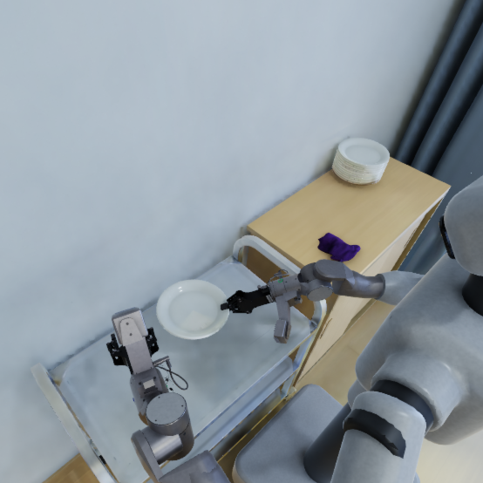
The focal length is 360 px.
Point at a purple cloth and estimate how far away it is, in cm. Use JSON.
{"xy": [339, 248], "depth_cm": 118.9}
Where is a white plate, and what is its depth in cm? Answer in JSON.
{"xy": [179, 312], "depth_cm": 99.5}
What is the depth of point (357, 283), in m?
0.918
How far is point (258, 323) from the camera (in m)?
1.137
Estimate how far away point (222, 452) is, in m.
1.415
